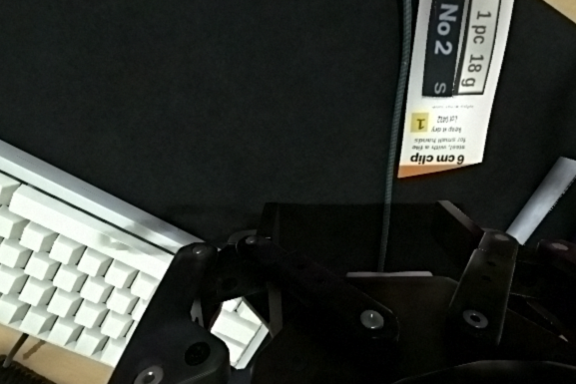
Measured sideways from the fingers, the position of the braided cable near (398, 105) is 3 centimeters right.
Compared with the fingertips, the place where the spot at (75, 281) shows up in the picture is lower.
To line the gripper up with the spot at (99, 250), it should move 17 centimeters left and 4 centimeters down.
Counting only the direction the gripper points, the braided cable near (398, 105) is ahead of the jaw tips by 4 centimeters.
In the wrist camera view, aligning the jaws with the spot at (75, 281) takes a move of 19 centimeters left and 6 centimeters down.
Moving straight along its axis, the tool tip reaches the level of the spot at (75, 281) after 1 centimeter.
